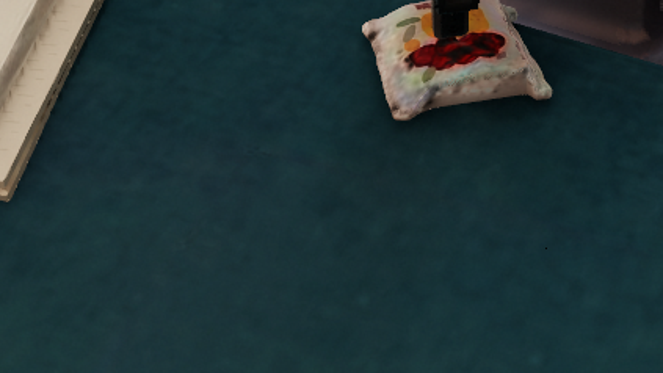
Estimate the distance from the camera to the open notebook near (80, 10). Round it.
about 102 centimetres
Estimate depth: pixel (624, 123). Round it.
about 93 centimetres
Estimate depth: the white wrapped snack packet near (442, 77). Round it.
about 93 centimetres
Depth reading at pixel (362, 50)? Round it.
about 99 centimetres
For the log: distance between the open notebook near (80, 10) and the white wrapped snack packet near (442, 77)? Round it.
about 26 centimetres
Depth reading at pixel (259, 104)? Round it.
about 97 centimetres
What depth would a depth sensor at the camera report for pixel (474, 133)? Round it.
about 93 centimetres
